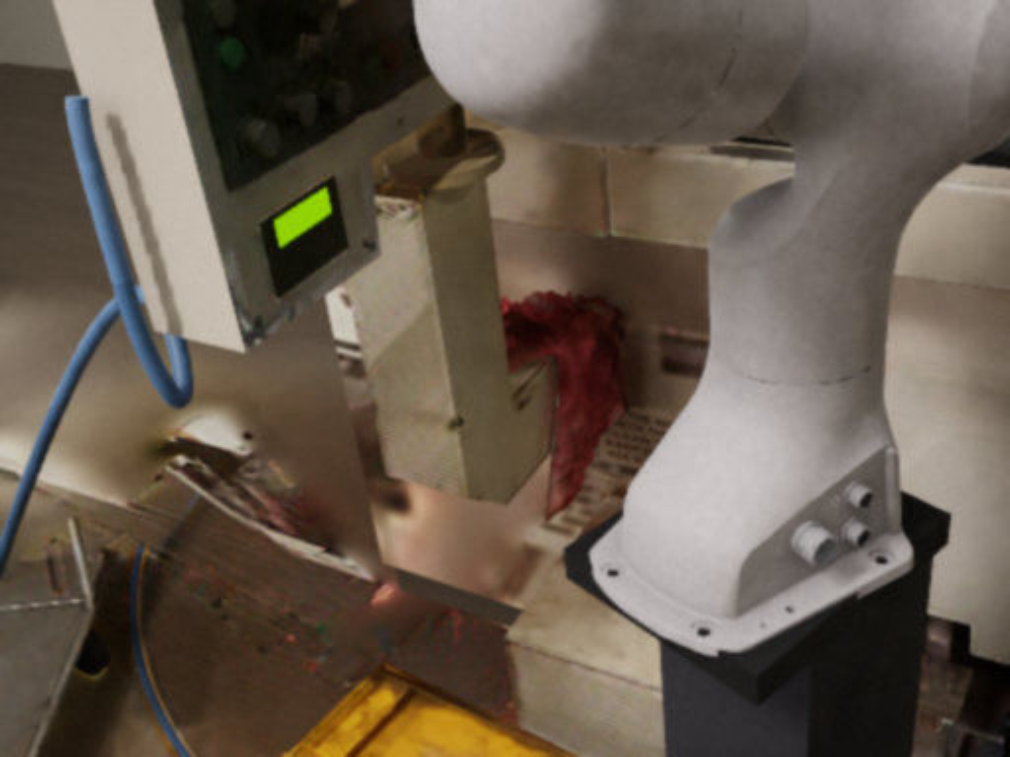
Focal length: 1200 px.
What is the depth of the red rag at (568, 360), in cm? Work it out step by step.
Actual span ≈ 20.7 cm
Edges: (561, 295), (583, 480)
Apparent span = √((583 − 561)² + (480 − 295)²) = 186 px
Distance = focal length × actual span ÷ apparent span = 1200 × 20.7 ÷ 186 = 133.5 cm
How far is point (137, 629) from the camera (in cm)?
186.6
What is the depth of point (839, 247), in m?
0.67
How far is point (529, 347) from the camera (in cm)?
128.4
